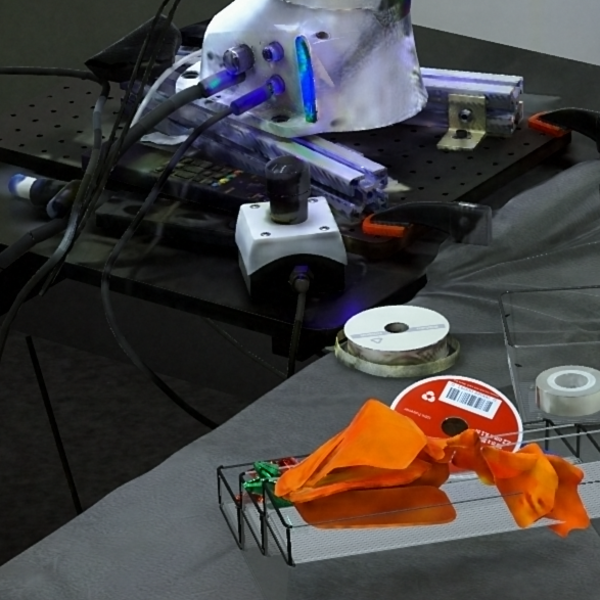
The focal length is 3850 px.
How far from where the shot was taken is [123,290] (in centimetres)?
317.8

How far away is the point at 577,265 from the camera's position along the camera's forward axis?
3162mm

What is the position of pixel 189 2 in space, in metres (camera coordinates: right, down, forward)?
(-0.107, -0.289, 3.748)

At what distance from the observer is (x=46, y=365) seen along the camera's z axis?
184.26 inches

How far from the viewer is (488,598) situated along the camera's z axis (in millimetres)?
2667

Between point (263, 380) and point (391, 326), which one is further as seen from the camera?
point (263, 380)

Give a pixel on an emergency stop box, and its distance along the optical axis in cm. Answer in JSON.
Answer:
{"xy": [291, 232], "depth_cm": 310.5}

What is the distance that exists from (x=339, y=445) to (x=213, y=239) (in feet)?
2.060

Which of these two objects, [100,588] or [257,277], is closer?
[100,588]

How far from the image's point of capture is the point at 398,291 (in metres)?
3.129

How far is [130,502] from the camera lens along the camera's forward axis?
9.238ft

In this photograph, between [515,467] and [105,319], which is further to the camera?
[105,319]

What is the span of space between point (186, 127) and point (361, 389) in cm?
48.8

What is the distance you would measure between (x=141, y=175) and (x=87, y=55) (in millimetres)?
362

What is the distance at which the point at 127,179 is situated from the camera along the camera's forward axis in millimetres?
3308

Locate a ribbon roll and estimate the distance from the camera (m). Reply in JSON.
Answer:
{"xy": [372, 330], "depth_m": 3.018}

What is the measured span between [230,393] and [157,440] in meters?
0.140

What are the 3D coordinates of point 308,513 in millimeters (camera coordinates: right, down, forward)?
(6, 144, 2594)

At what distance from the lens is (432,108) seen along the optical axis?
3.401 metres
